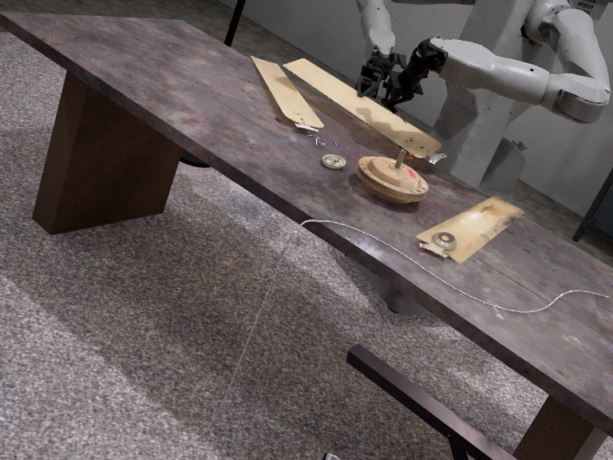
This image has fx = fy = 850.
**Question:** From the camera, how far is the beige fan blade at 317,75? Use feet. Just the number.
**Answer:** 8.8

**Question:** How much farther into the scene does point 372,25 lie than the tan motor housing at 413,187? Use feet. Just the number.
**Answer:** 2.4

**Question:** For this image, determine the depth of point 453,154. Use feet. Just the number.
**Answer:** 9.5

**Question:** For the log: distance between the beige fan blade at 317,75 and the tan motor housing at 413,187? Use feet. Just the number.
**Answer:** 2.3

